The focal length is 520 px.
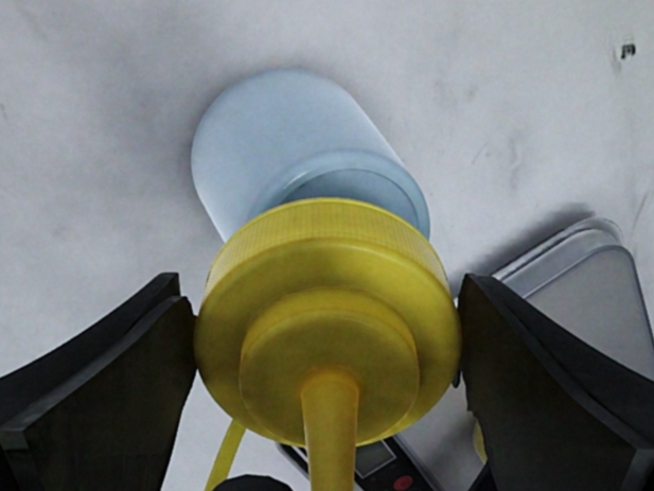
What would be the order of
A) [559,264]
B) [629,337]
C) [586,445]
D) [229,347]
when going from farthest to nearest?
1. [629,337]
2. [559,264]
3. [229,347]
4. [586,445]

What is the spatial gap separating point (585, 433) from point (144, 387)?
70mm

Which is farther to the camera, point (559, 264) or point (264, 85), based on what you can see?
point (559, 264)

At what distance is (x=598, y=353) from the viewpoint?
86 millimetres

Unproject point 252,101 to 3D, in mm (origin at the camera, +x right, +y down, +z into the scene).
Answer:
(-25, -49, 177)

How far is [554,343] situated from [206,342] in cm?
7.0

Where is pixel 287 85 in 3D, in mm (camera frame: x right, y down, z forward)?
(-14, -55, 182)

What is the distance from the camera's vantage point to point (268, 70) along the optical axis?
198 millimetres

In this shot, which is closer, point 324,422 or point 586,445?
point 586,445

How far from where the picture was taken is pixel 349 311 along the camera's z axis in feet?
0.34

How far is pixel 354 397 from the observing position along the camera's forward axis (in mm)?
104

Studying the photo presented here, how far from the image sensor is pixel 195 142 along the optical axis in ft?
0.66

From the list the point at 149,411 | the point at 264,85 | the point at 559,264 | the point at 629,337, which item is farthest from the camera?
the point at 629,337

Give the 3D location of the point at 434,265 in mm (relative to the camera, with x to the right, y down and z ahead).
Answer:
(24, 4, 115)

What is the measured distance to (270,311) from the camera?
0.11 m

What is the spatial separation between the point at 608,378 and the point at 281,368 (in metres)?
0.06

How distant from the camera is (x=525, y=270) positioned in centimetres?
24.6

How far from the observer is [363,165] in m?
0.14

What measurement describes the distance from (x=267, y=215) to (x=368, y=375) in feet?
0.14

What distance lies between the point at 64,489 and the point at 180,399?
0.155 ft

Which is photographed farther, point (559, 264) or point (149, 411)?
point (559, 264)

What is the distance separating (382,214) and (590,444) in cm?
6.5

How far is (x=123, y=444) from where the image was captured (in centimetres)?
8.3
